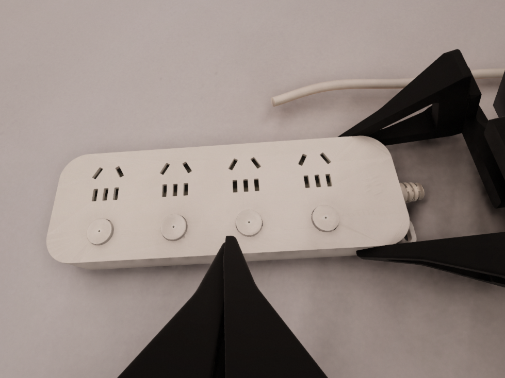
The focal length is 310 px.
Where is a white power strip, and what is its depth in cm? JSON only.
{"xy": [161, 224], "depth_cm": 17.4}
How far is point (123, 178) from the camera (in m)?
0.190
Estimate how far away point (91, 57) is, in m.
0.279
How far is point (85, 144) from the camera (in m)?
0.239
